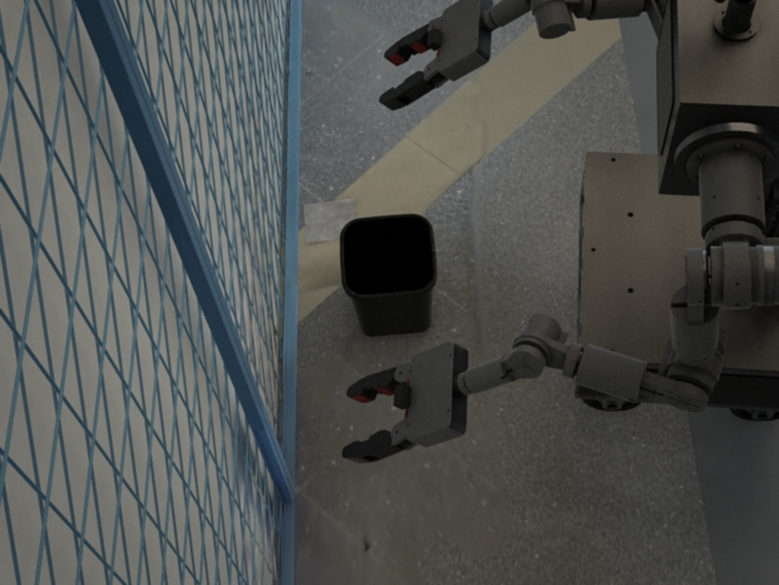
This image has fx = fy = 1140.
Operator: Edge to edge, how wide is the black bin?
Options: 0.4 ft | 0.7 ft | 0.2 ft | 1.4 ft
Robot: 0.7 ft
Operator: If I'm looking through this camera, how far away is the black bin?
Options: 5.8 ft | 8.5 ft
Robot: 8.5 ft
